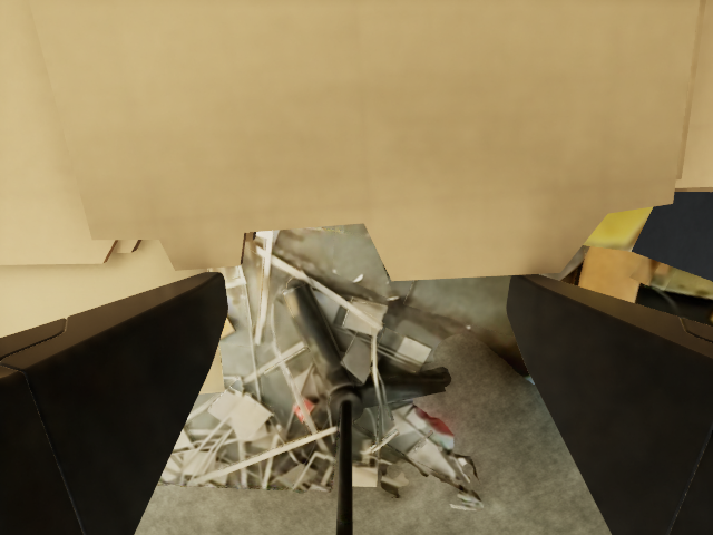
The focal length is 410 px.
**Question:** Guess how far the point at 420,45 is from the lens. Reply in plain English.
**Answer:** In camera coordinates, the point at 420,45 has a depth of 3.0 inches.

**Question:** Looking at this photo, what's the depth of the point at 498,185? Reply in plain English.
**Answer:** The distance between the lens and the point at 498,185 is 3.3 inches.

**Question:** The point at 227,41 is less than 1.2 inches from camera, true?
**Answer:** no

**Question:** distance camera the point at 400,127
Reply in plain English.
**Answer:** The depth at the point at 400,127 is 3.1 inches.

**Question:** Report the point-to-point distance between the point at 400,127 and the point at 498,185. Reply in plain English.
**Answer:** Straight-line distance, the point at 400,127 to the point at 498,185: 0.9 inches.

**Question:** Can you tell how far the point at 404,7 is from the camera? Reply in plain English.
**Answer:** From the viewpoint of this photo, the point at 404,7 is 2.9 inches away.

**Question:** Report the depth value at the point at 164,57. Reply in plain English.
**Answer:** The z-distance from the camera to the point at 164,57 is 3.0 inches.

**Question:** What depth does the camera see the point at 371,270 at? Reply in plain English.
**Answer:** The z-distance from the camera to the point at 371,270 is 34.7 inches.

